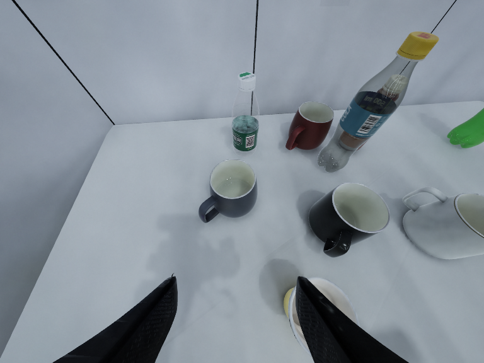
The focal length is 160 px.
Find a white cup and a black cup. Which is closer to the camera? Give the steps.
White cup: pixel (441, 227), depth ≈ 25.3 cm
Black cup: pixel (357, 202), depth ≈ 29.4 cm
Compare the depths: 25.3 < 29.4
Answer: white cup
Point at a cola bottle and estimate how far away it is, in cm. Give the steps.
Position in the image: (360, 110)
Edges: (361, 86), (392, 114)
Span in the image = sqrt((392 - 361)^2 + (114 - 86)^2) = 42 px
Physical span ≈ 6.2 cm
Distance = focal length * physical span / span in the image = 160 * 6.2 / 42 = 23.6 cm
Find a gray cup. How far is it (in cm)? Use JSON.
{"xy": [236, 181], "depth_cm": 34.5}
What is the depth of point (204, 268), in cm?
27.5
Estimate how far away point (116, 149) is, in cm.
41.7
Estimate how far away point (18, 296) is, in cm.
28.7
